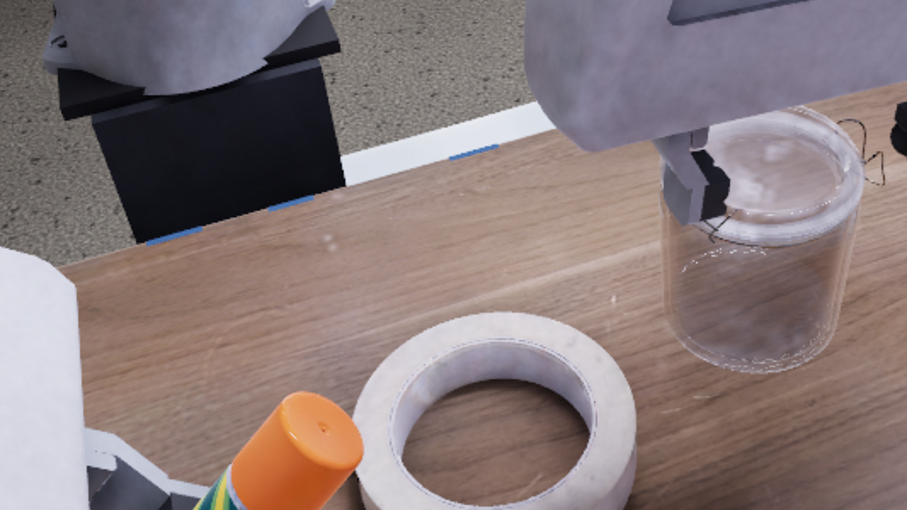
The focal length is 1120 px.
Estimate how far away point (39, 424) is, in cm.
29.7
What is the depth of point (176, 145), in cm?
69.6
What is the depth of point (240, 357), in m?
0.511
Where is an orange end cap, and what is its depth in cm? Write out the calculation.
Pixel: (302, 464)
Endpoints: (258, 429), (334, 492)
Size in the image = sqrt((334 - 258)^2 + (492 - 429)^2) = 99 px
True size ≈ 2.6 cm
Depth = focal length * true size / size in the image = 1120 * 2.6 / 99 = 29.4 cm
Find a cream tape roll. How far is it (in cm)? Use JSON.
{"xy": [613, 461], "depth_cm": 42.6}
